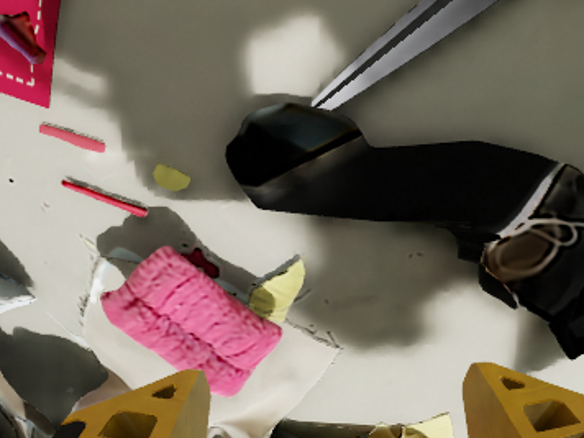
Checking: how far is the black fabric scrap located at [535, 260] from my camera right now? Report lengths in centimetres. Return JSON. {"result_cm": 16.5}
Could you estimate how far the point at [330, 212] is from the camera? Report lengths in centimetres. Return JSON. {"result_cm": 18.2}
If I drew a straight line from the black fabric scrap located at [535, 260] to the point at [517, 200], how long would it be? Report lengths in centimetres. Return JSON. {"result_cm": 2.6}
